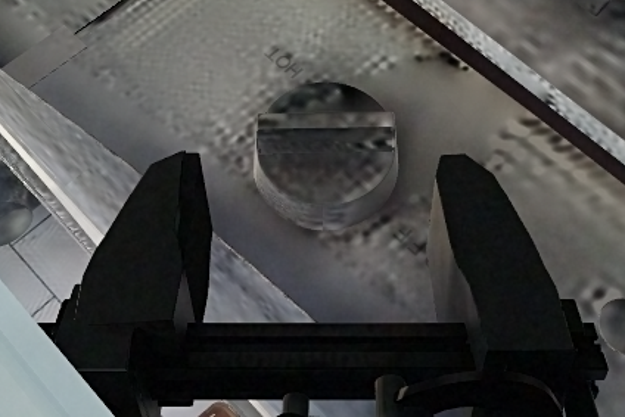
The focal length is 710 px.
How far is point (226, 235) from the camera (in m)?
0.193
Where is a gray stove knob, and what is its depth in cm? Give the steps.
Position in the image: (320, 165)
Endpoints: (325, 82), (325, 229)
Size in pixels = 229 - 82 = 147 px
Real size ~ 4.1 cm
Distance from the camera = focal length * real size / size in pixels = 710 * 4.1 / 147 = 19.8 cm
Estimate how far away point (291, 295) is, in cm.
18.6
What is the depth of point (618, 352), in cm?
18.0
